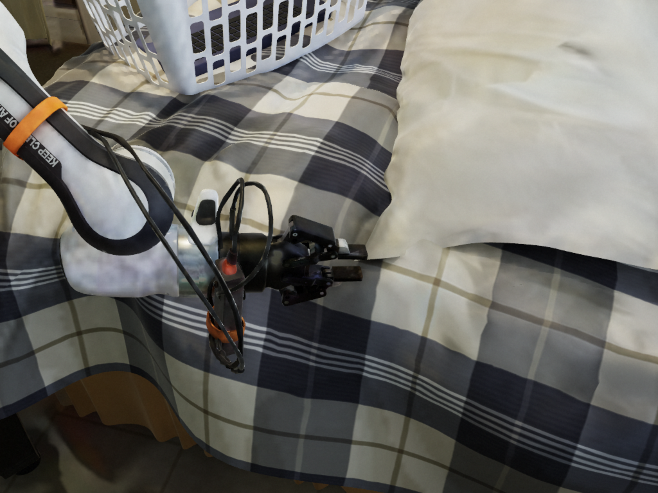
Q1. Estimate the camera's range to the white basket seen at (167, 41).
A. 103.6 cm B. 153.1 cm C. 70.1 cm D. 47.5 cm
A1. A.

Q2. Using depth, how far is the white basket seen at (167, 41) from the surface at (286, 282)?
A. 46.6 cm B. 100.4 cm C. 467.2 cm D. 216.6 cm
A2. A.

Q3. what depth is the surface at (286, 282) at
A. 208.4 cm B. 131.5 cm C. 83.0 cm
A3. C.

